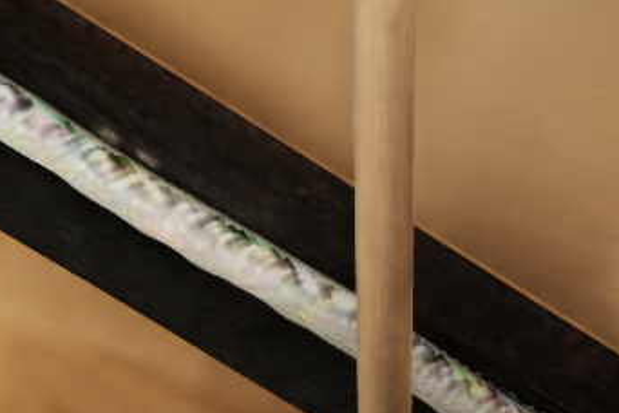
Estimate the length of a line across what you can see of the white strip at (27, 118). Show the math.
True size ≈ 1.6 cm
Endpoints: (10, 146), (41, 97)
Apparent size = √((41 − 10)² + (146 − 97)²) = 58 px
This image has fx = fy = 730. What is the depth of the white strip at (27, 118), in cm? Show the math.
Distance from the camera = focal length × true size ÷ apparent size = 730 × 1.6 ÷ 58 = 20.1 cm
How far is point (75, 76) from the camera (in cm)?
19.8
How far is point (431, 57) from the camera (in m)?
0.24
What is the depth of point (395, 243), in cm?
14.0
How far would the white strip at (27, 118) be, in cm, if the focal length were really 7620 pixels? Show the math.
Distance from the camera = focal length × true size ÷ apparent size = 7620 × 1.6 ÷ 58 = 210.2 cm
